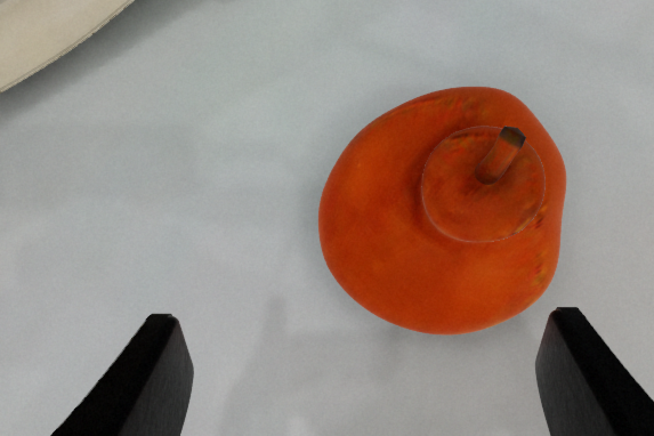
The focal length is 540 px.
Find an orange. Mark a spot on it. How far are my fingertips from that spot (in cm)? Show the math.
Where the fingertips would meet: pixel (364, 340), depth: about 12.3 cm
Orange: pixel (438, 244), depth: about 16.3 cm
Ahead = object depth - fingertip depth = 16.3 - 12.3 = 4.0 cm
Right of the fingertips: about 2.2 cm
Down from the fingertips: about -1.9 cm
Distance = sqrt(ahead^2 + right^2 + down^2) = sqrt(4.0^2 + 2.2^2 + (-1.9)^2) = 4.9 cm
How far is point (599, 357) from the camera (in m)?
0.10
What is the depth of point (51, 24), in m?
0.22
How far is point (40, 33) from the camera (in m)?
0.21
